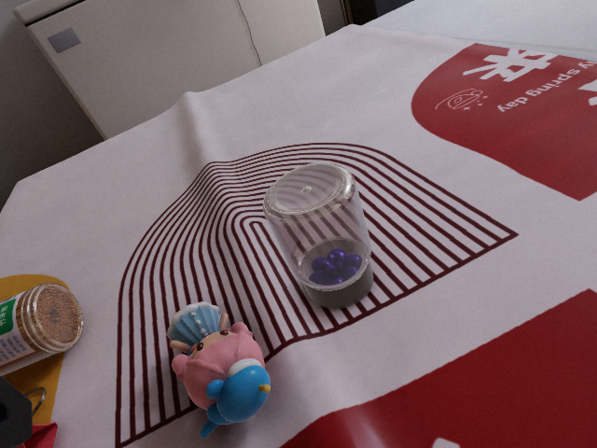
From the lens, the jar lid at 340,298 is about 17 cm away.
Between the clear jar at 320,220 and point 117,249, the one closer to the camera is the clear jar at 320,220.
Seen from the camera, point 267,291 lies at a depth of 19 cm.
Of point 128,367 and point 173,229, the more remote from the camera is point 173,229.
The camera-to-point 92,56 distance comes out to 167 cm.
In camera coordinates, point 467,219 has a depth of 20 cm.
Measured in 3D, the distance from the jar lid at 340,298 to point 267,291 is 4 cm.
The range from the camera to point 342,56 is 47 cm.
